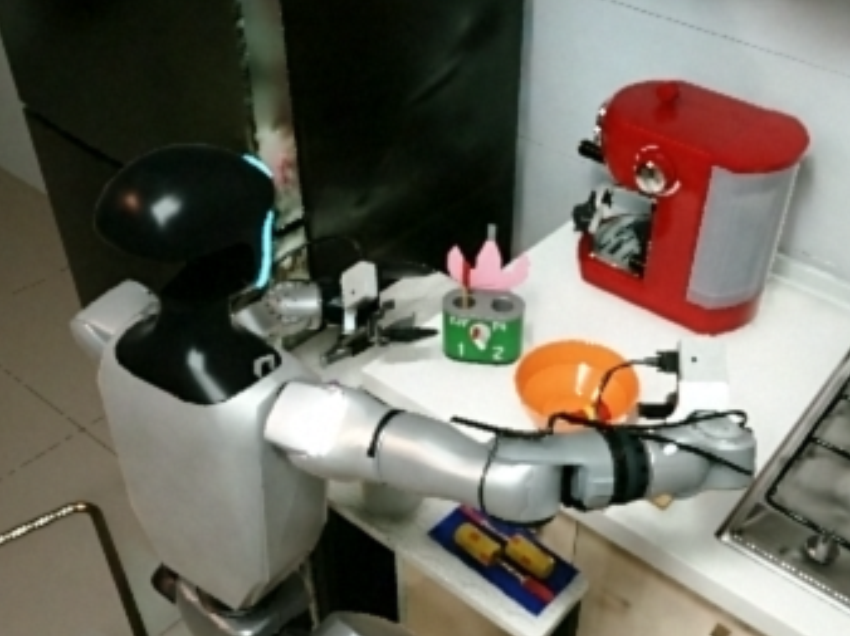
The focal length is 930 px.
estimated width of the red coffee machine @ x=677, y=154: 245 mm
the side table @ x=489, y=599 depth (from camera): 1055 mm
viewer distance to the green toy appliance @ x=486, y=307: 1207 mm
